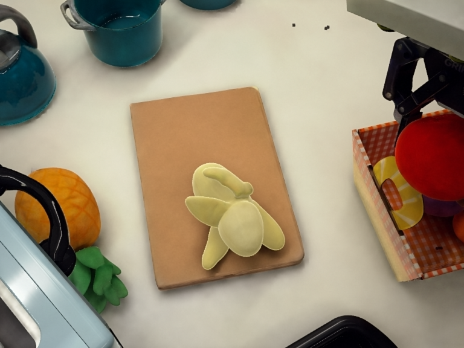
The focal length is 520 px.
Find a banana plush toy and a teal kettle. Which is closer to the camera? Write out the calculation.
Banana plush toy: at (231, 226), depth ≈ 55.0 cm
Teal kettle: at (29, 96), depth ≈ 66.0 cm
Compare the depths: 55.0 < 66.0
Answer: banana plush toy
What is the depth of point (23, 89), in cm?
65.1
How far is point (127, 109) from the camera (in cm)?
70.0
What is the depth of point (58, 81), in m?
0.716
